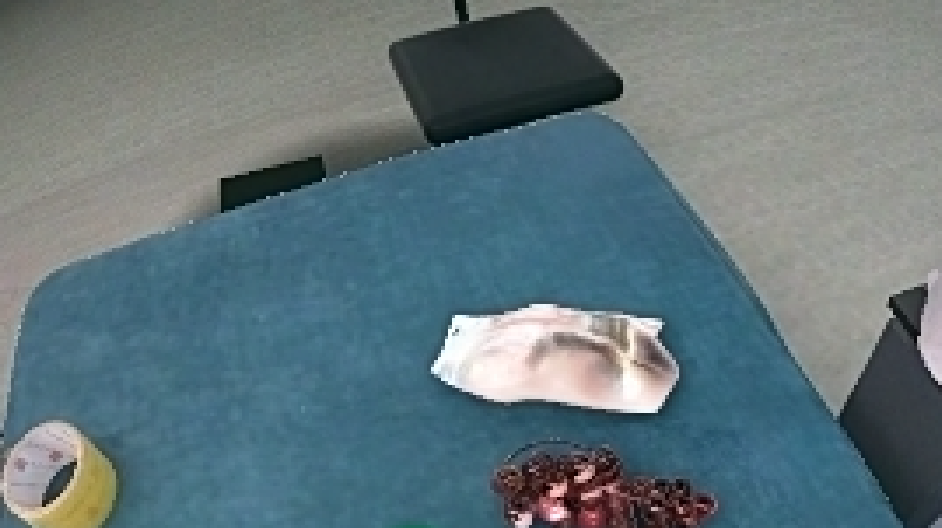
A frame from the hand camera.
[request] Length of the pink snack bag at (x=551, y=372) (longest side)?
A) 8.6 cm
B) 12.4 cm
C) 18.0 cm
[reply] C)
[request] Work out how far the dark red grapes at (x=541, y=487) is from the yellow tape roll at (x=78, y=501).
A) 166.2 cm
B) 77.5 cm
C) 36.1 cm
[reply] C)
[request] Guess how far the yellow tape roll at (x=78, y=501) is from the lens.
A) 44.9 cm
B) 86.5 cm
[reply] A)
